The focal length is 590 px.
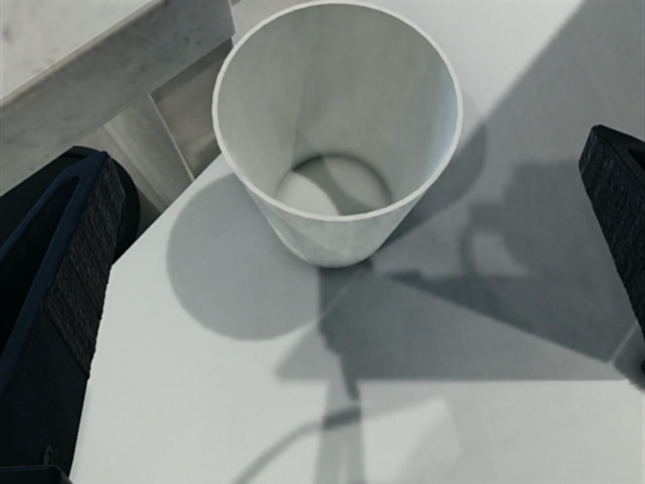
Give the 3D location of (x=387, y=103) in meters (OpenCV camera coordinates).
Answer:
(0.025, -0.053, 0.224)

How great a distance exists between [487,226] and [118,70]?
16.5 centimetres

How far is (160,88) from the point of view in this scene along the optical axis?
0.22m

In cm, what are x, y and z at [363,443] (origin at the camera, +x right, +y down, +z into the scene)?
(1.6, 8.1, 23.6)

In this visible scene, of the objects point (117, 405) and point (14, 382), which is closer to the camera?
point (14, 382)

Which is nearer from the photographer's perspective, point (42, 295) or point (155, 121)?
point (42, 295)

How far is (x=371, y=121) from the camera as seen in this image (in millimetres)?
239

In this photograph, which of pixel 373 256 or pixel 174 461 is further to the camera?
pixel 373 256

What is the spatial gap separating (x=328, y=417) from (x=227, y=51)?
0.501 ft

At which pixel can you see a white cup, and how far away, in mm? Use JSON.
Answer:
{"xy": [322, 96], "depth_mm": 231}

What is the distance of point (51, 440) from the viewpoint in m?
0.09

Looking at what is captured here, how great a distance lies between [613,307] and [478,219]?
0.223ft

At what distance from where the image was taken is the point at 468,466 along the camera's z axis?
233 millimetres

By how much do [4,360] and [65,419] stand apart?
0.02 meters

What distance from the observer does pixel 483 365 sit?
0.804 ft

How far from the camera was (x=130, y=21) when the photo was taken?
185 millimetres

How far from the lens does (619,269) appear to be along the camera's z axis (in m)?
0.11

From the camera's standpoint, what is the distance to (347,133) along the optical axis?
25.4 centimetres
